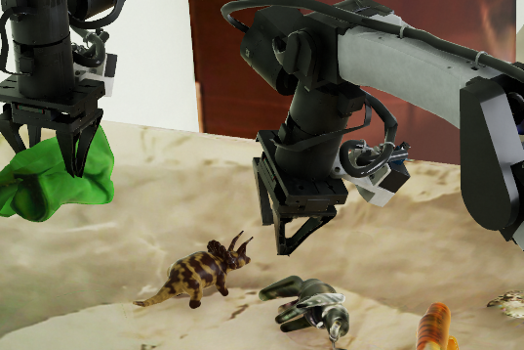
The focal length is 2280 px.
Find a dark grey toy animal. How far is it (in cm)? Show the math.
Position in the image: (320, 306)
Edges: (300, 329), (318, 279)
Size in the image = sqrt((318 - 300)^2 + (329 - 279)^2) = 53 px
Real size: about 5.7 cm
Distance = focal length * real size / size in the image = 2280 * 5.7 / 53 = 245.2 cm
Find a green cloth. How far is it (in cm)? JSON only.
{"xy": [19, 187], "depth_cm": 223.3}
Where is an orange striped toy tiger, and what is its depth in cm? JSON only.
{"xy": [432, 326], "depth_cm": 218.9}
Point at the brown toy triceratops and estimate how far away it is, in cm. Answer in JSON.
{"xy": [212, 263], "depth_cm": 235.0}
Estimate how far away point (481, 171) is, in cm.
193.7
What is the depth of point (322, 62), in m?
2.093
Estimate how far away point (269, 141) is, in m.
2.232
